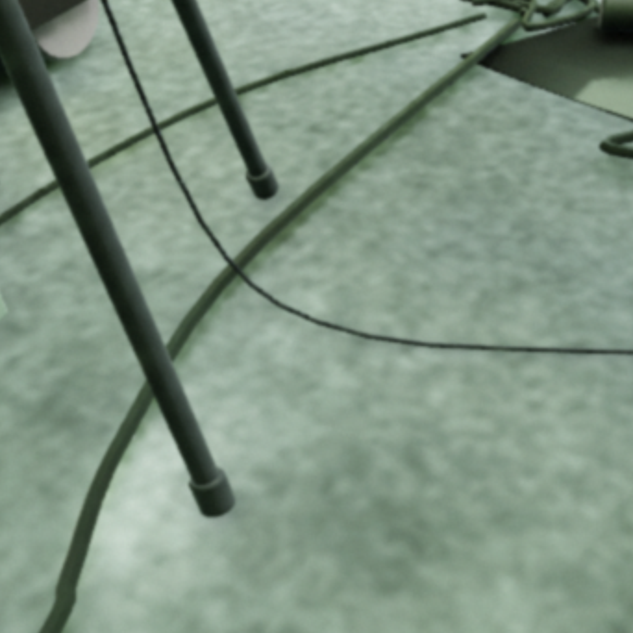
please estimate depth for the spot at <111, 186>
(in millimetres)
989
For the spot at <186, 87> and the spot at <600, 180>, whose distance to the camera is larger?
spot at <186, 87>
How much is the distance from the spot at <385, 434> to the spot at <554, 354> (millimetres)?
170
camera to the spot at <509, 465> distance pls
(in millimetres)
665
Is the spot at <385, 434> nearer the camera than the spot at <49, 30>, or is it the reverse?
spot at <385, 434>
Length of the straight line joining the spot at <111, 186> and the spot at <509, 465> (millimetres)?
548
Is the spot at <554, 354> nearer than 400 mm to the camera or not?
No
